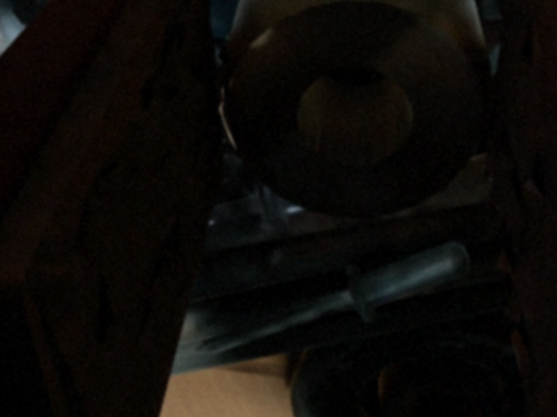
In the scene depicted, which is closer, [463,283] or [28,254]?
[28,254]

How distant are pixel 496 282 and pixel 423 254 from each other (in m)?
0.015

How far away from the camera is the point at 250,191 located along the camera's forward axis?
122 mm

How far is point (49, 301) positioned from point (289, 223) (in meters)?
0.089

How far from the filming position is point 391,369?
15.4cm

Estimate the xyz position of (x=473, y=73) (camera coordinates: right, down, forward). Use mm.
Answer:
(15, -10, 63)

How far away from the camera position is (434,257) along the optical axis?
0.118 meters

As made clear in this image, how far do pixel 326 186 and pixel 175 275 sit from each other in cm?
1.8

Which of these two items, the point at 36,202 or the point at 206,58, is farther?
the point at 206,58

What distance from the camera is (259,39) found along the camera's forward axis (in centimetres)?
6.3

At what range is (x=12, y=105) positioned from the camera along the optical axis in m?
0.042

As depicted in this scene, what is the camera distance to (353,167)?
0.070m

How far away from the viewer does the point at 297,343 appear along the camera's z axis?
137 millimetres

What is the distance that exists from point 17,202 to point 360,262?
0.301 ft

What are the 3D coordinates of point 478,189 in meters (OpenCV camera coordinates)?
(0.028, -0.003, 0.116)

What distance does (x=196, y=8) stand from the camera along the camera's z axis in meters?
0.062

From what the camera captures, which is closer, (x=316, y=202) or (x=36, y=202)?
(x=36, y=202)
